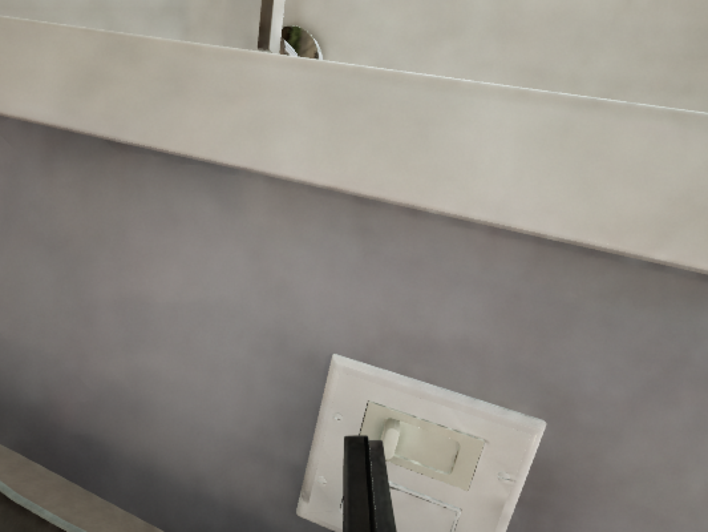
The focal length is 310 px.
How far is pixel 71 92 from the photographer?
0.567 ft

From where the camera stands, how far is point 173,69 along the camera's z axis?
16.1 cm

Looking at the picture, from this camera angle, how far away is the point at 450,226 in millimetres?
166

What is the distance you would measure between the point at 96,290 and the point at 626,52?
472mm

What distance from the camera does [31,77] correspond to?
0.582ft

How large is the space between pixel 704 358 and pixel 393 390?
0.150 metres

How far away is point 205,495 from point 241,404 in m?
0.082

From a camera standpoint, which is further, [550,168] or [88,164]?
[88,164]

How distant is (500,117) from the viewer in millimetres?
135

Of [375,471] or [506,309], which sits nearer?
[375,471]

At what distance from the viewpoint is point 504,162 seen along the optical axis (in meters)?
0.135

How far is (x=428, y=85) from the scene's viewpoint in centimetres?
14.0

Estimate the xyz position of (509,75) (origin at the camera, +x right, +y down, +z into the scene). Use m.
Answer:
(0.146, -0.180, 0.294)

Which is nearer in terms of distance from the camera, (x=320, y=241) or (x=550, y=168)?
(x=550, y=168)

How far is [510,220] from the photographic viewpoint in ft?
0.444

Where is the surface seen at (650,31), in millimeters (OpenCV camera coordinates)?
(249, -198, 267)

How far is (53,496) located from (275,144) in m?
0.252
